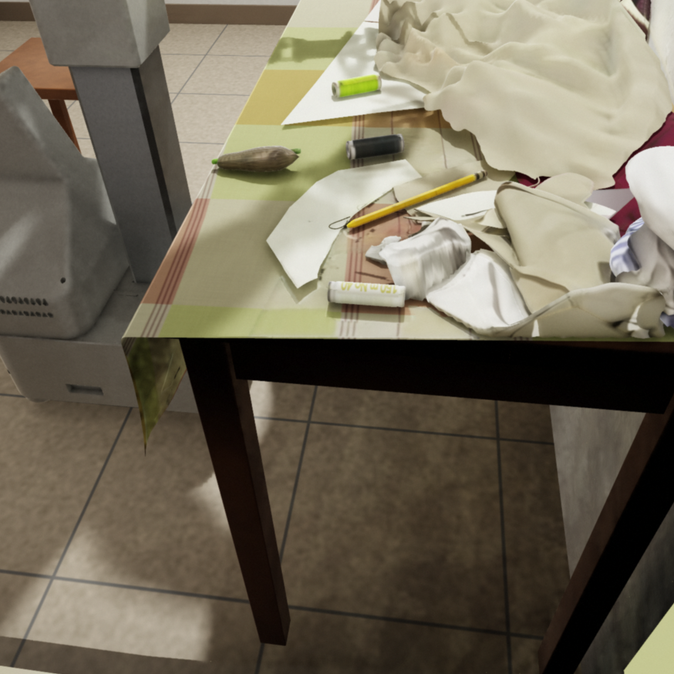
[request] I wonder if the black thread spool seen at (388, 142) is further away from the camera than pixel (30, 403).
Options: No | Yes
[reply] No
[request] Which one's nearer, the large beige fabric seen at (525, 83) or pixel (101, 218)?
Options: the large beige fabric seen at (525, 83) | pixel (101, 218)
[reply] the large beige fabric seen at (525, 83)
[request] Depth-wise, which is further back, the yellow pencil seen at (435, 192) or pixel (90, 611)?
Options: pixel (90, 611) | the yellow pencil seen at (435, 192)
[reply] pixel (90, 611)
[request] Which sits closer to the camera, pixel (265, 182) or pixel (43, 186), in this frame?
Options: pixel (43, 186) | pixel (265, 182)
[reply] pixel (265, 182)
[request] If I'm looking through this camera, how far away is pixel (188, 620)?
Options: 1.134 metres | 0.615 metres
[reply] 1.134 metres
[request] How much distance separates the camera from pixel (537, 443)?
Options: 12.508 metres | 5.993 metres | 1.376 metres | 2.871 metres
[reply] 1.376 metres
